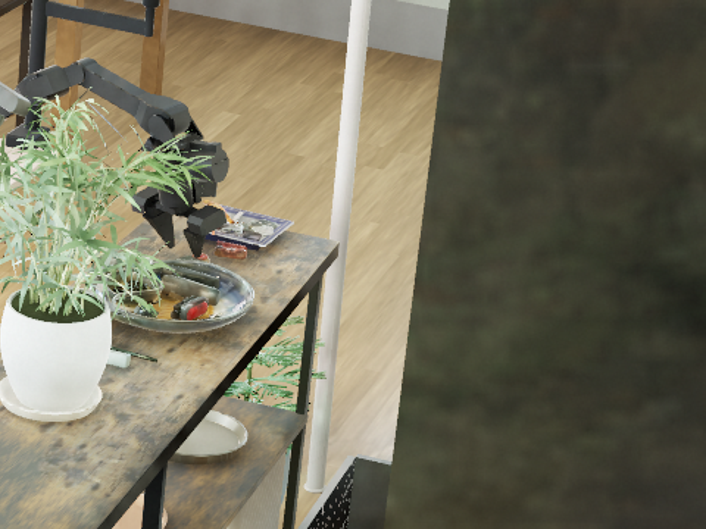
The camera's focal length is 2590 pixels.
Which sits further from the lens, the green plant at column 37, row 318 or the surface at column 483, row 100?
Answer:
The surface at column 483, row 100
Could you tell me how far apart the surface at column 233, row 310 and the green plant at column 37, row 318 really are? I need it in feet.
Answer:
Roughly 1.8 ft
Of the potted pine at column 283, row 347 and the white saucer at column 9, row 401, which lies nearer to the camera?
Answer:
The white saucer
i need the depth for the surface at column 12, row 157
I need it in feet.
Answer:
Roughly 16.4 ft
